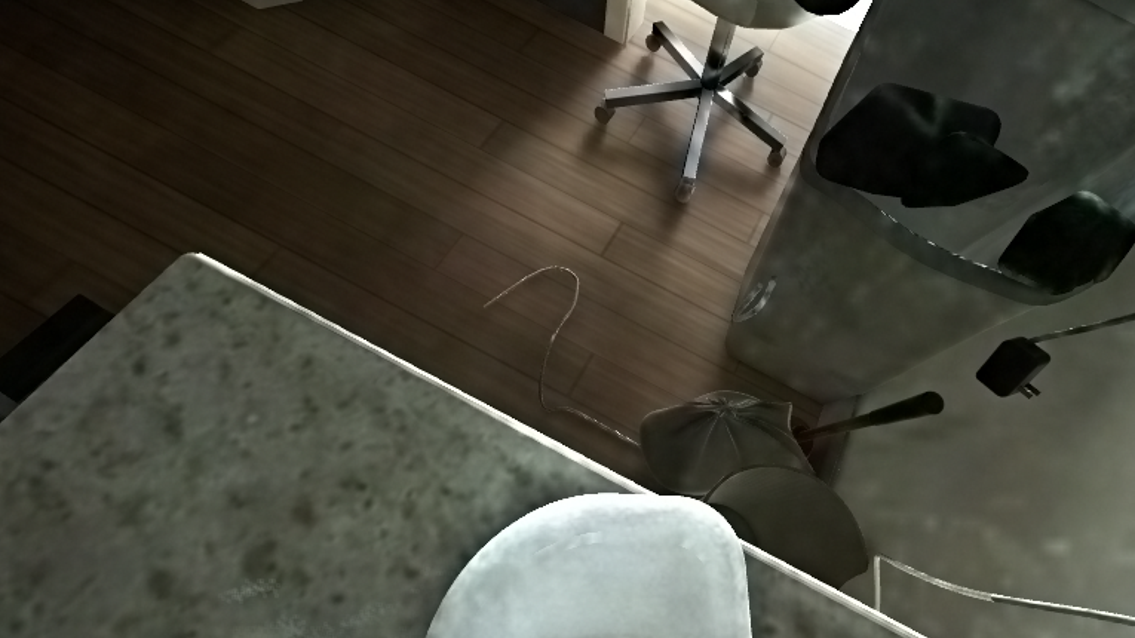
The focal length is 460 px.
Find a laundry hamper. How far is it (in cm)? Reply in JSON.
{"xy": [975, 85], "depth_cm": 68.8}
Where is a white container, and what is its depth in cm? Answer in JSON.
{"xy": [601, 603], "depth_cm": 9.0}
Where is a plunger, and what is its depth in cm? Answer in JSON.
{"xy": [929, 405], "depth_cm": 63.5}
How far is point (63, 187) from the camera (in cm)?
105.0
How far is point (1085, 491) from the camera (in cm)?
44.8
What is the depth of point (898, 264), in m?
0.57
